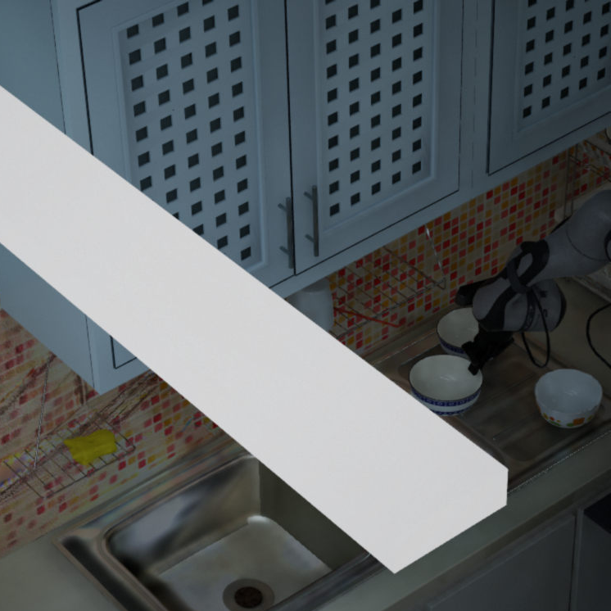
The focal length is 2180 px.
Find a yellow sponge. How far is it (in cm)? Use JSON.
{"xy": [101, 445], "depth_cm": 424.3}
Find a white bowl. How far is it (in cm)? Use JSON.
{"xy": [572, 389], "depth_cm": 466.4}
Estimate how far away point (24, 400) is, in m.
4.222
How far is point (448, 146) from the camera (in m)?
4.101
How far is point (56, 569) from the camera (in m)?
4.370
